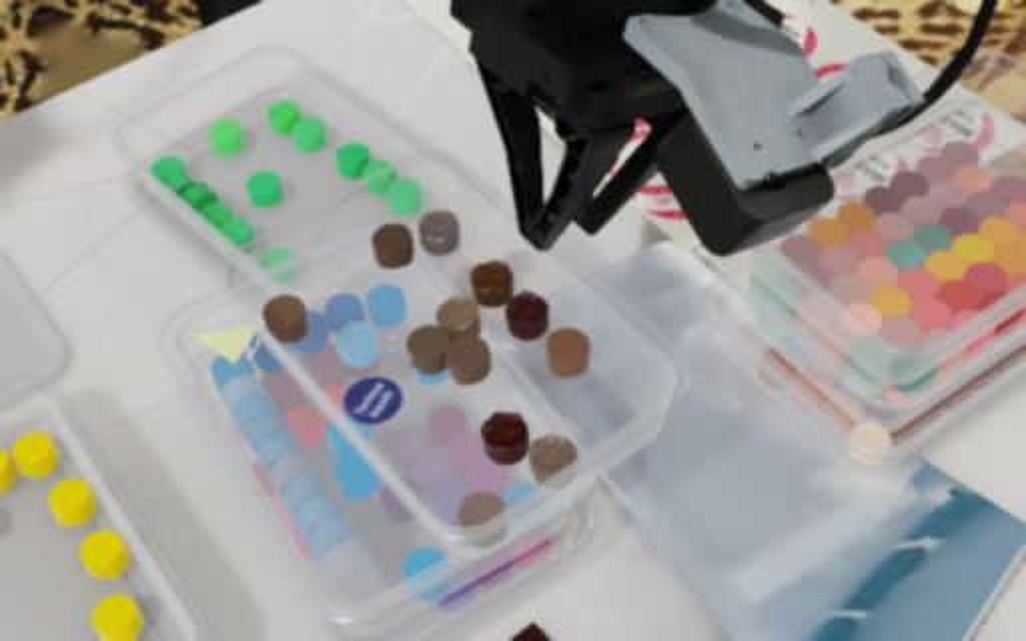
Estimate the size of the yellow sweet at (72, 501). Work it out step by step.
Real span ≈ 2.1 cm
Opposite edges: (62, 481), (84, 524)
Span in the image = sqrt((84 - 62)^2 + (524 - 481)^2) = 48 px
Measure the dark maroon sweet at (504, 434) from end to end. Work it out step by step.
Real span ≈ 1.9 cm
Opposite edges: (504, 412), (504, 464)
Span in the image = 464 - 412 = 52 px
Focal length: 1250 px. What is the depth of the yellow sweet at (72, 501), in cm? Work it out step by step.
Distance = focal length * real span / span in the image = 1250 * 2.1 / 48 = 54.7 cm
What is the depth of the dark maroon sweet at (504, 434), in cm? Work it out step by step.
Distance = focal length * real span / span in the image = 1250 * 1.9 / 52 = 45.7 cm
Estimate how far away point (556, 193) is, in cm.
45.2
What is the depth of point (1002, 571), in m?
0.455
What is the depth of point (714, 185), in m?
0.373
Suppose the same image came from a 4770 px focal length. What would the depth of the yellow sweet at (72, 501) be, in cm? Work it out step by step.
Distance = focal length * real span / span in the image = 4770 * 2.1 / 48 = 208.7 cm
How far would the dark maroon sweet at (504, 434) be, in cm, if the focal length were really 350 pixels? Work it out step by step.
Distance = focal length * real span / span in the image = 350 * 1.9 / 52 = 12.8 cm
